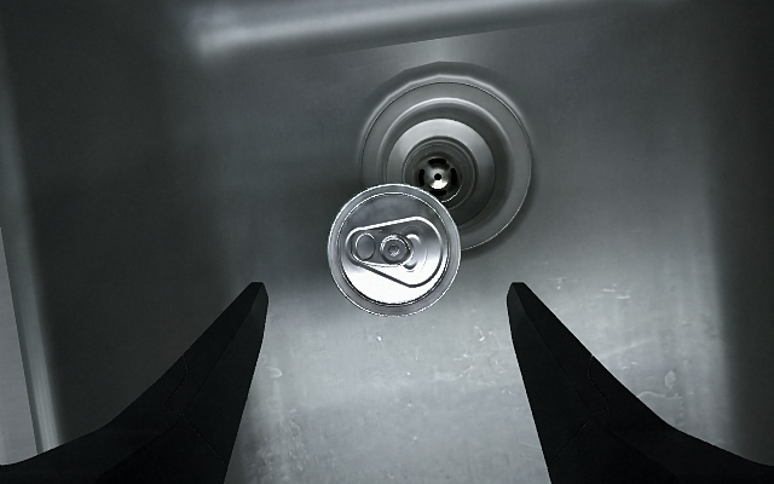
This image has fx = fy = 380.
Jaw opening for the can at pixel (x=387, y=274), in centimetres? The can at pixel (x=387, y=274): about 5.4 centimetres.
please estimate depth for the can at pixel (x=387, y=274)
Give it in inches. Close to 6.0 inches.
